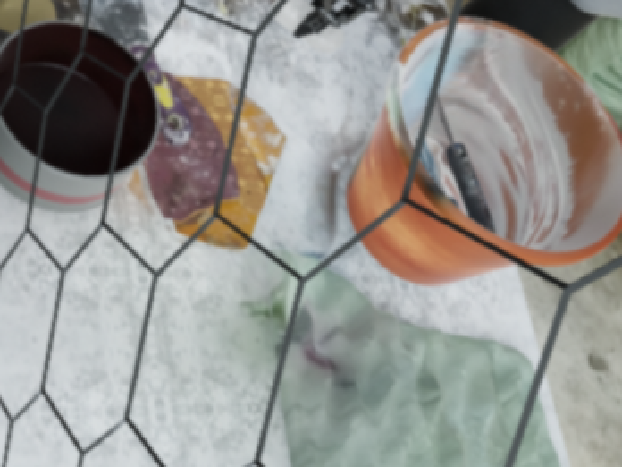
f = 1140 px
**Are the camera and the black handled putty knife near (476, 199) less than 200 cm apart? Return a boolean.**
True

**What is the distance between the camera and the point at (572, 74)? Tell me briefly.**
About 126.3 cm from the camera.

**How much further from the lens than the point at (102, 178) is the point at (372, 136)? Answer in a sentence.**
It's 16.8 cm farther away.

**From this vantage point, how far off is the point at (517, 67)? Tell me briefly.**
Somewhere near 127.3 cm.

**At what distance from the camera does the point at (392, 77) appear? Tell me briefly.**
Approximately 113.0 cm.

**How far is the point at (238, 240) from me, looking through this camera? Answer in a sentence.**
I'd estimate 118.0 cm.

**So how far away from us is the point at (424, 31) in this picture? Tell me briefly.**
Roughly 117.7 cm.

